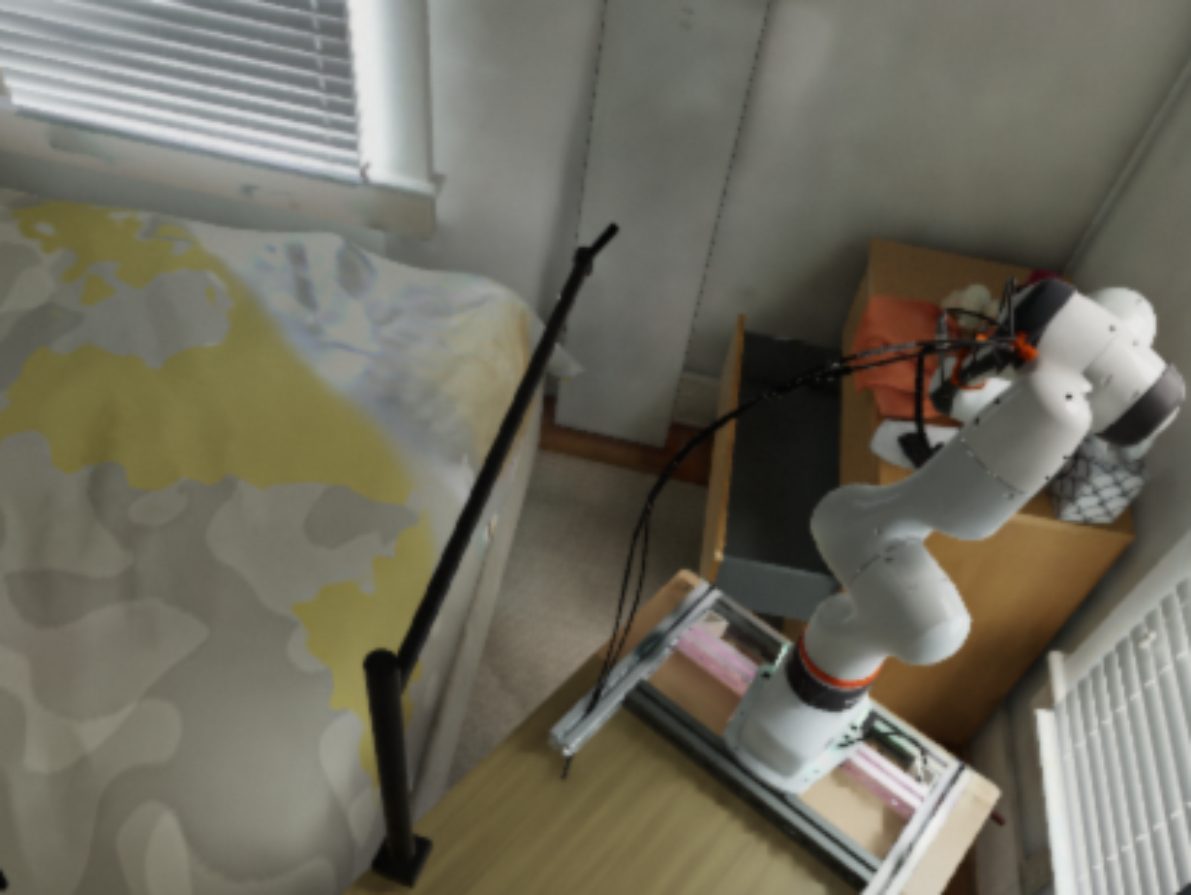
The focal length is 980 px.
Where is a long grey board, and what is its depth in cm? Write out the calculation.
Position in the image: (646, 149)
Edge pixels: (584, 181), (720, 210)
Apparent size = √((720 - 584)² + (210 - 181)²) = 139 px
Actual size ≈ 32.8 cm
Distance from the camera = focal length · actual size / apparent size = 980 · 32.8 / 139 = 231.3 cm
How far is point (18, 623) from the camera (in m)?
1.48
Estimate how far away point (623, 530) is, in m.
2.65
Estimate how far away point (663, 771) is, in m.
1.44
